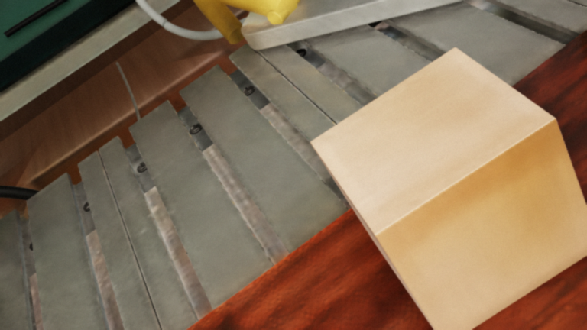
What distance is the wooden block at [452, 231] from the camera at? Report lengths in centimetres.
20.9
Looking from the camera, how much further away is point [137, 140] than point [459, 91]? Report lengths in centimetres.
21.8
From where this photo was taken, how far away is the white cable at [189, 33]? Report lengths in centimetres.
68.9
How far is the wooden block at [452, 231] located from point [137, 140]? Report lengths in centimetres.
28.0
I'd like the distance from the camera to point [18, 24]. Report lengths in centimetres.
79.1
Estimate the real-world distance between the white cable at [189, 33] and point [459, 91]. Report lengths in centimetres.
49.5
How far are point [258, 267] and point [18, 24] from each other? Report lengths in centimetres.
59.7
